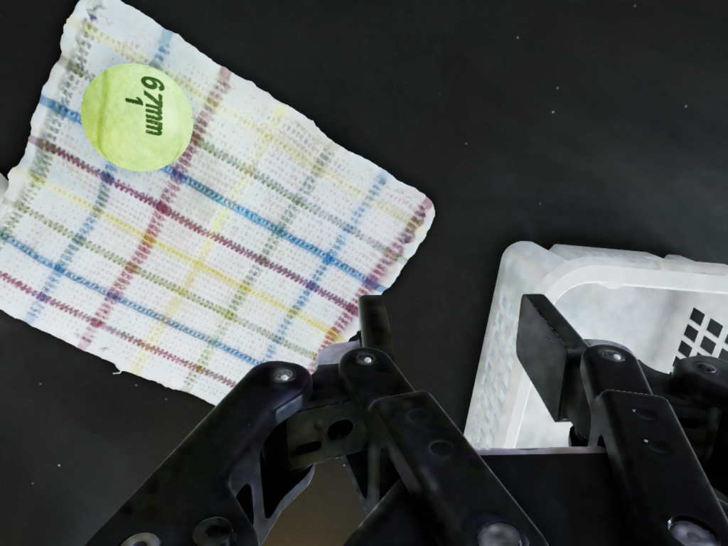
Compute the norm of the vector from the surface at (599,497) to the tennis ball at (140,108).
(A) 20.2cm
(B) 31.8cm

(B)

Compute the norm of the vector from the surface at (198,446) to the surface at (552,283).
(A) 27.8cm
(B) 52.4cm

(A)

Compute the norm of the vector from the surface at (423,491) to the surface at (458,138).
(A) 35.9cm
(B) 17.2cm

(A)

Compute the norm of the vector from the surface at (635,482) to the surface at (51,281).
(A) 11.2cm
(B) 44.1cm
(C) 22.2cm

(B)

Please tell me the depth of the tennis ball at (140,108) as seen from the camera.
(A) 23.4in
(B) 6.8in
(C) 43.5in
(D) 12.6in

(D)

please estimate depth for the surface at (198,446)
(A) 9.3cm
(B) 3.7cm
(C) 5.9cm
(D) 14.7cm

(A)

